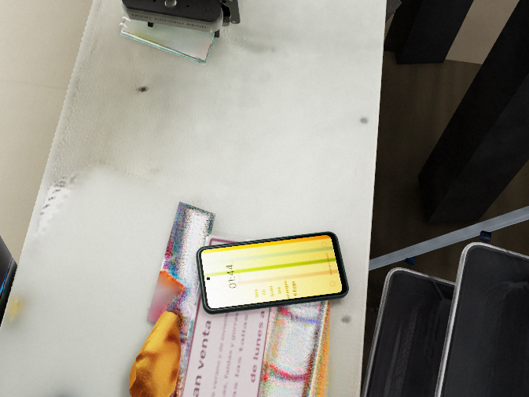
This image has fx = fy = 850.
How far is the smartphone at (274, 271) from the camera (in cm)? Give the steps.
True size ≈ 17.1 cm
Endpoints: (199, 281), (343, 263)
Size in the image = √((343 - 199)² + (281 - 263)²) = 145 px
Distance = focal length × true size / size in the image = 850 × 17.1 / 145 = 100.2 cm
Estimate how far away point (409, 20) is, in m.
2.254
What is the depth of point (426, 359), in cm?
177.8
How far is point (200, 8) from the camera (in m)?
0.986
